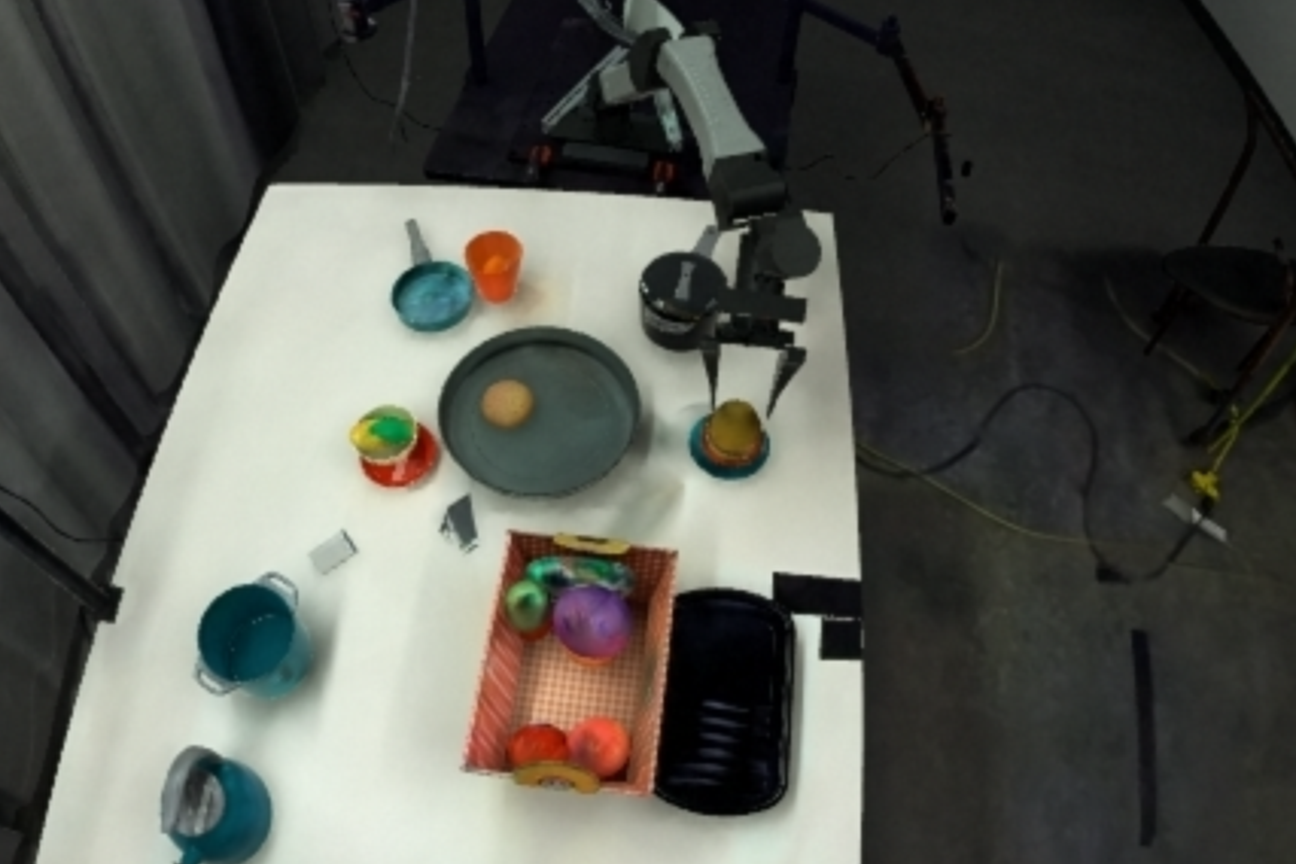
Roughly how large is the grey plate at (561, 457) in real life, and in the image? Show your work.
Real size ≈ 25.0 cm
Edge pixels: (438, 413), (641, 413)
Apparent size = 641 - 438 = 203 px
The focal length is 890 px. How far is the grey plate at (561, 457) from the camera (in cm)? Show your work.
Depth = focal length * real size / apparent size = 890 * 25.0 / 203 = 109.6 cm
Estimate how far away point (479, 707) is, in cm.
83.4
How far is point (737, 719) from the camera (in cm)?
91.0
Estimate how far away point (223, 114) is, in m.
2.157
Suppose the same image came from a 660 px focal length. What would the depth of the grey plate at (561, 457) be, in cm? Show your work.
Depth = focal length * real size / apparent size = 660 * 25.0 / 203 = 81.3 cm
